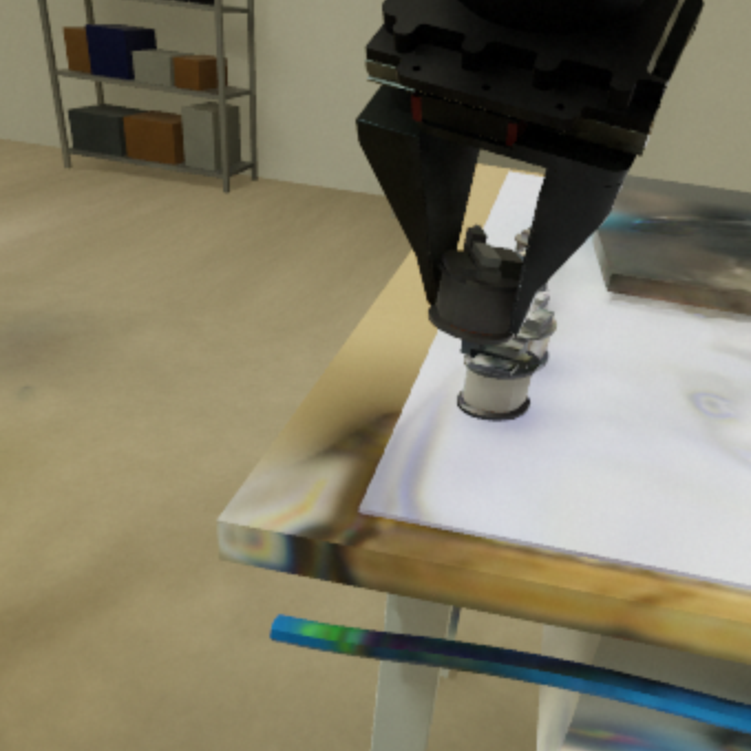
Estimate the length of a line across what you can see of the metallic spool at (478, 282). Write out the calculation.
True span ≈ 3.7 cm
Endpoints: (467, 341), (487, 243)
Apparent span = sqrt((487 - 467)^2 + (341 - 243)^2) = 100 px
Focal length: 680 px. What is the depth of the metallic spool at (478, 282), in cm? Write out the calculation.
Distance from the camera = focal length * true span / apparent span = 680 * 3.7 / 100 = 25.2 cm
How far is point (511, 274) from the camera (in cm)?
24.6
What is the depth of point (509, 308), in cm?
24.7
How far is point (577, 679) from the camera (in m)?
0.264
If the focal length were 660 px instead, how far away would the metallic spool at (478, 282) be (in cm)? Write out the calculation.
Distance from the camera = focal length * true span / apparent span = 660 * 3.7 / 100 = 24.4 cm
